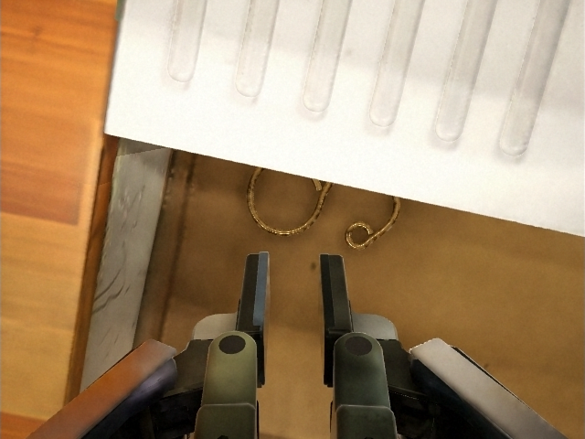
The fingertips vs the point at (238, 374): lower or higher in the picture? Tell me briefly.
In the picture, the fingertips appear higher than the point at (238, 374).
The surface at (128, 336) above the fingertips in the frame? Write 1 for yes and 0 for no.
0.
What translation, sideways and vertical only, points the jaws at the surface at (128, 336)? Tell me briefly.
I'd say 0.069 meters to the left and 0.050 meters down.
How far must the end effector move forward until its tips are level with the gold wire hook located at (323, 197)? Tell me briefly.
Roughly 0.080 meters ahead of the tips.
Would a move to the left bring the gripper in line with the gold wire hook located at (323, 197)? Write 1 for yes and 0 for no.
0
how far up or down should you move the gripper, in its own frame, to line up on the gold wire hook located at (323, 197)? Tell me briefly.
Move the gripper 0.011 meters down.
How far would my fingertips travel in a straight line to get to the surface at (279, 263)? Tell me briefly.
About 0.077 meters.
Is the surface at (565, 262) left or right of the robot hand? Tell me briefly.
My answer: right.
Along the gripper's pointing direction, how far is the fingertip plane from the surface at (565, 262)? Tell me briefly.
0.064 meters in the pointing direction.
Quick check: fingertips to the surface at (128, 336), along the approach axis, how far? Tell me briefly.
Roughly 0.029 meters ahead of the tips.
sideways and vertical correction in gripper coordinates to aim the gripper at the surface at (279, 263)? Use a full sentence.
It's 0.007 meters to the left and 0.039 meters down in the gripper's frame.
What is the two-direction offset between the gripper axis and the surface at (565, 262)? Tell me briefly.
Go 0.126 meters to the right and 0.036 meters down.
